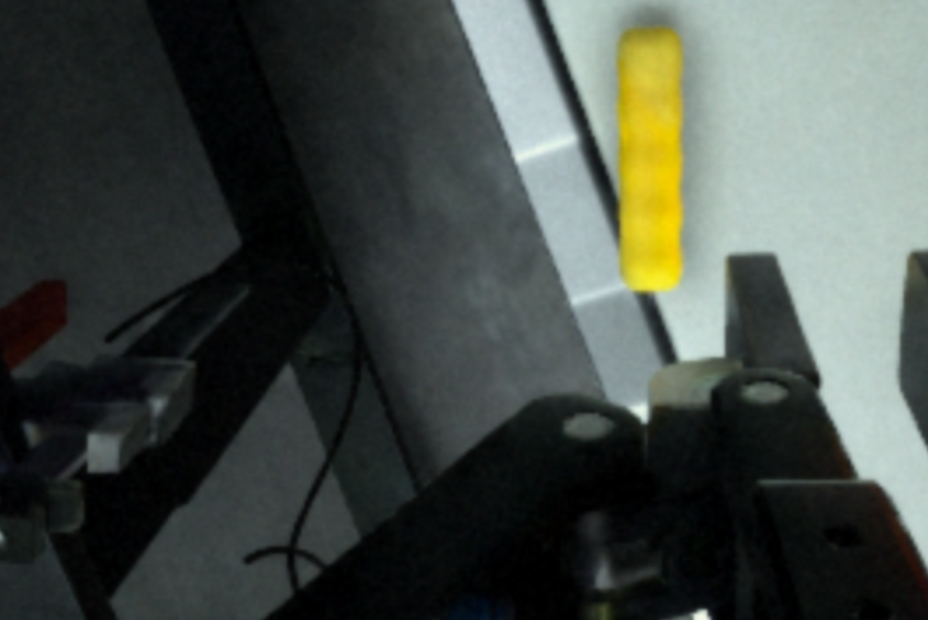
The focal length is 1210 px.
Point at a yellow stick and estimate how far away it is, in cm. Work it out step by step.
Position in the image: (660, 152)
Opposite edges: (649, 28), (649, 290)
Size in pixels = 290 − 28 = 262 px
Actual size ≈ 5.4 cm
Depth = focal length × actual size ÷ size in pixels = 1210 × 5.4 ÷ 262 = 24.9 cm
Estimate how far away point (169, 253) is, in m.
1.193
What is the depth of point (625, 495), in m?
0.118
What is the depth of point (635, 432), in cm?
11.8
